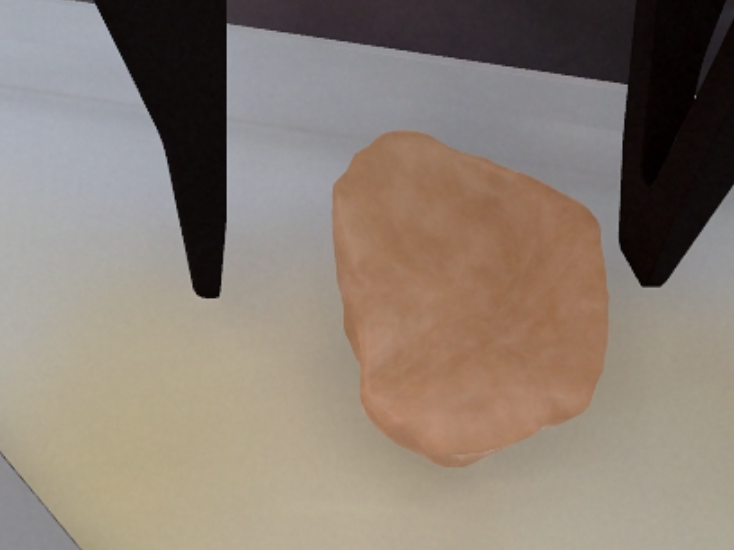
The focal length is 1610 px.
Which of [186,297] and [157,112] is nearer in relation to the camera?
[157,112]

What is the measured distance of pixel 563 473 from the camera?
9.29 inches

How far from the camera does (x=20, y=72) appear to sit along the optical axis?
0.259 metres

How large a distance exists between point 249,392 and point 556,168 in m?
0.065

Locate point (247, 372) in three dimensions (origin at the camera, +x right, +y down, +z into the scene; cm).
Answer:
(-1.8, 1.4, 23.7)

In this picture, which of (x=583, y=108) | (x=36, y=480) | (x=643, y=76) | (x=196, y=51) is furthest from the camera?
(x=583, y=108)

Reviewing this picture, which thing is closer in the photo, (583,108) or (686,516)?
(686,516)

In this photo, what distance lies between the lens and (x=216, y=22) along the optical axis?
0.616 ft

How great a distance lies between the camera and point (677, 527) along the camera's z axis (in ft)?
0.768

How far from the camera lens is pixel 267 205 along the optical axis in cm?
25.1

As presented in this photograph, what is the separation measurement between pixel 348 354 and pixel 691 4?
0.073 meters

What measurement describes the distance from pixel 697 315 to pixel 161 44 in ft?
0.342

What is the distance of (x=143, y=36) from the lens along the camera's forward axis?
188 mm

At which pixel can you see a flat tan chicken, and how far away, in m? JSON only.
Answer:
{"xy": [474, 315], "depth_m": 0.231}

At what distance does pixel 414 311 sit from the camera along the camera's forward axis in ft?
0.748

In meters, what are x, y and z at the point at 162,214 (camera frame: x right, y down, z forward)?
(-0.032, -0.009, 0.248)

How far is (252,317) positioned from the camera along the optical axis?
241mm

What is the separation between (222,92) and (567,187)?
0.082 m
